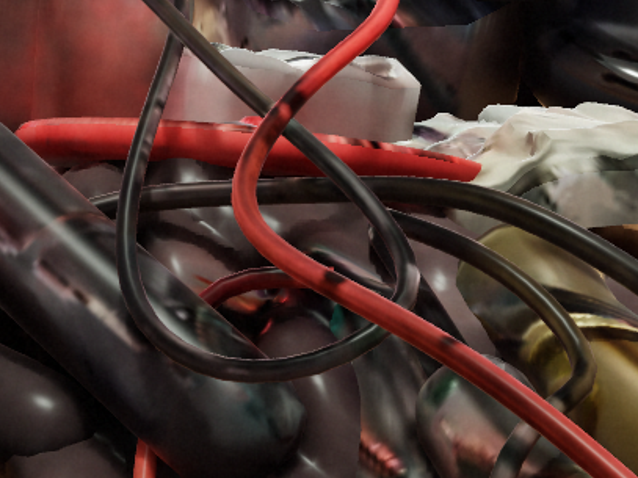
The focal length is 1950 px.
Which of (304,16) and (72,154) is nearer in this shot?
(72,154)

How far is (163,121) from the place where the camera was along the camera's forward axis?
0.300m

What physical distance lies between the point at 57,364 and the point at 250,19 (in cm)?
13.2

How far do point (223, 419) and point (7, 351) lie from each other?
4.2 cm

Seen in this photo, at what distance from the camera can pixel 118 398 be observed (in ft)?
0.869

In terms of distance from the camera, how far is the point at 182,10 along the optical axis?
0.302m

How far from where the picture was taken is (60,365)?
0.278 m

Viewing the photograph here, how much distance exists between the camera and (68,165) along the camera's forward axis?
325 mm

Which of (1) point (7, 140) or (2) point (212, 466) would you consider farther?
(1) point (7, 140)

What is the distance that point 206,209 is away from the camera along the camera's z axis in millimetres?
293

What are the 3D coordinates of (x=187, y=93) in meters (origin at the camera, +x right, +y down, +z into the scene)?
(-0.025, -0.028, 0.372)

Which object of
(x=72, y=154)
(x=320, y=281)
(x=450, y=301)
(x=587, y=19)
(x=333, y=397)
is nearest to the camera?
(x=320, y=281)

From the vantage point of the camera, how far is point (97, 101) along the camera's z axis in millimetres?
364

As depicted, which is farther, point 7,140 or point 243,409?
point 7,140

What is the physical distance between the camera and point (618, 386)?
0.814 feet

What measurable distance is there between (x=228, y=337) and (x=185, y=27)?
55 millimetres

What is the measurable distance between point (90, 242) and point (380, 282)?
0.045 metres

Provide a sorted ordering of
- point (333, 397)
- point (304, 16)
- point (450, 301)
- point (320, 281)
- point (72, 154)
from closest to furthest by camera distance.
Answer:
point (320, 281) < point (333, 397) < point (450, 301) < point (72, 154) < point (304, 16)

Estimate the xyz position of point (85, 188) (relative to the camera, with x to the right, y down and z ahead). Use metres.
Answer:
(-0.036, -0.008, 0.299)

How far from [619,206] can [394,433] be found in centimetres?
6.7

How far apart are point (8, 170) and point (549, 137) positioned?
0.287 feet

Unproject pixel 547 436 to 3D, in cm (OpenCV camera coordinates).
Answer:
(2.6, 2.2, 21.8)

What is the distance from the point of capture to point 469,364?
225 mm
